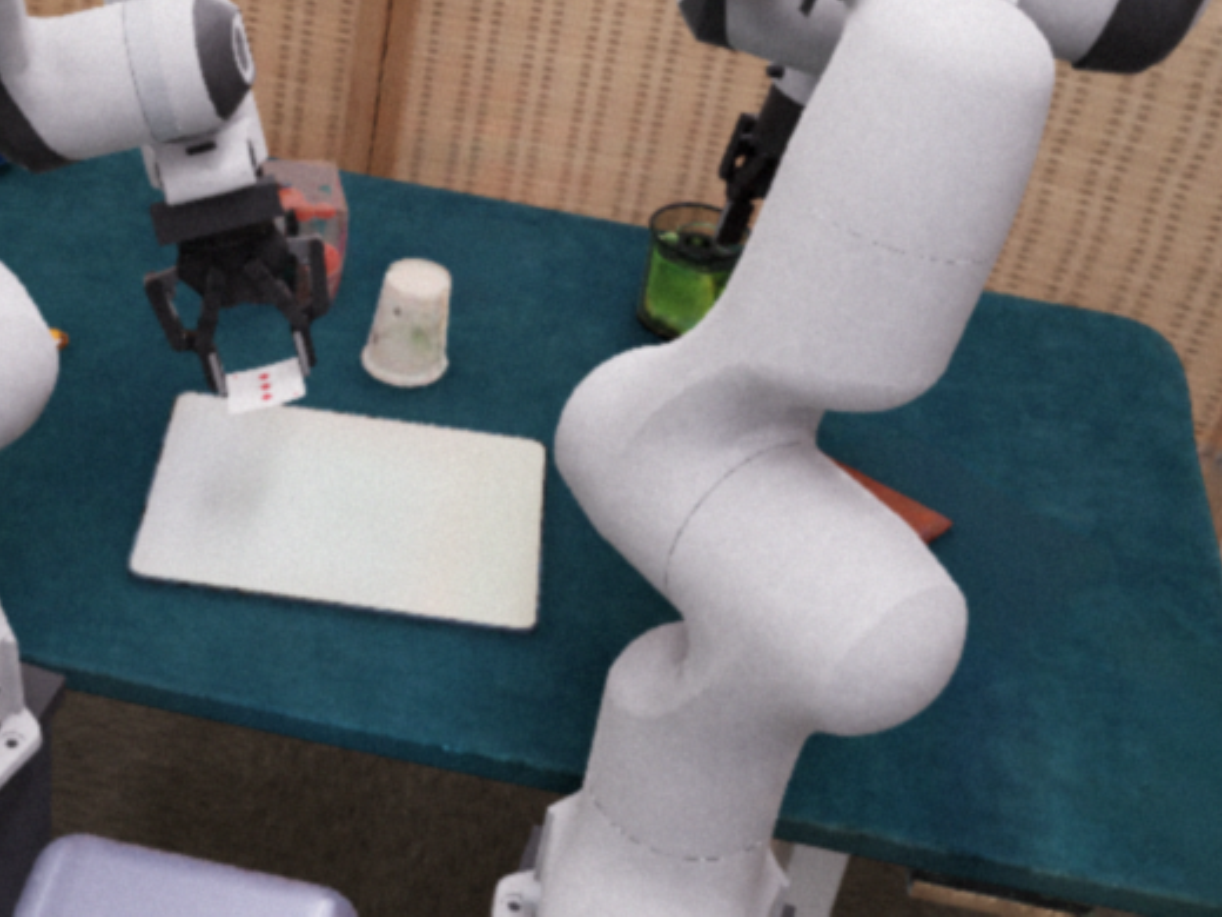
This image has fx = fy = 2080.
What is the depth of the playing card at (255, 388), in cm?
156.0
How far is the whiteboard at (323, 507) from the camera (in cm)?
159.7
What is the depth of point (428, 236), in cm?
193.7
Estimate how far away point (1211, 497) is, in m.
2.288
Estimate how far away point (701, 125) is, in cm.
225.5
